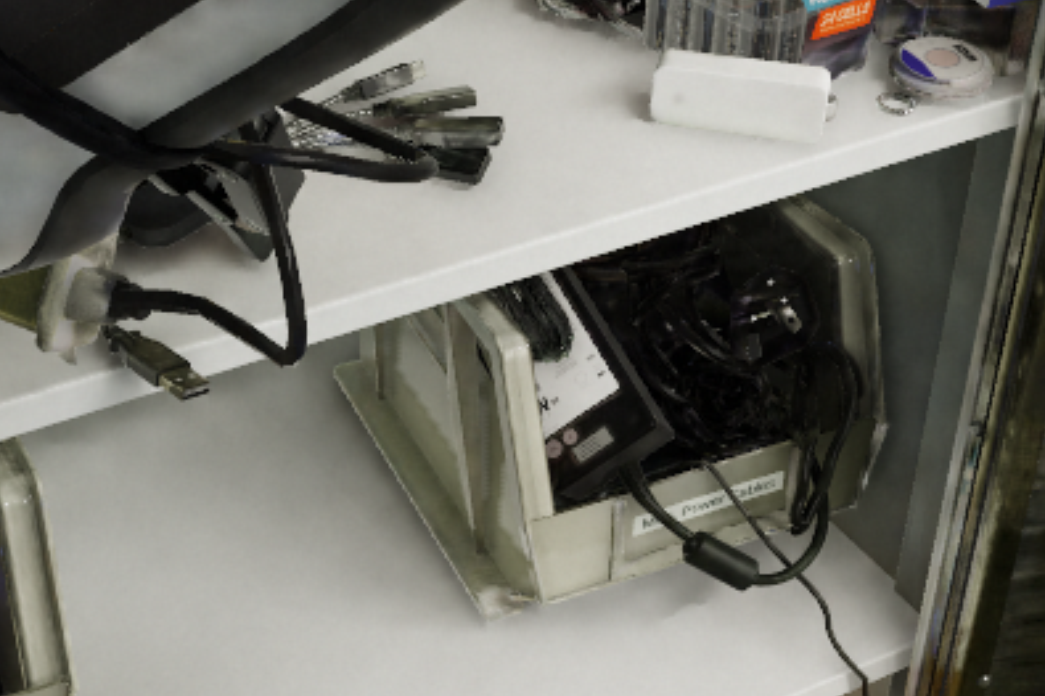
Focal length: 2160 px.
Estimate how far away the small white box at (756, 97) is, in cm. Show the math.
True span ≈ 6.8 cm
Opposite edges: (653, 85), (824, 106)
Apparent span = √((824 − 653)² + (106 − 85)²) = 172 px
Depth = focal length × true span / apparent span = 2160 × 6.8 / 172 = 85.4 cm
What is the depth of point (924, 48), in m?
0.911
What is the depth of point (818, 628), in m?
1.095
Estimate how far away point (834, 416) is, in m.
1.095
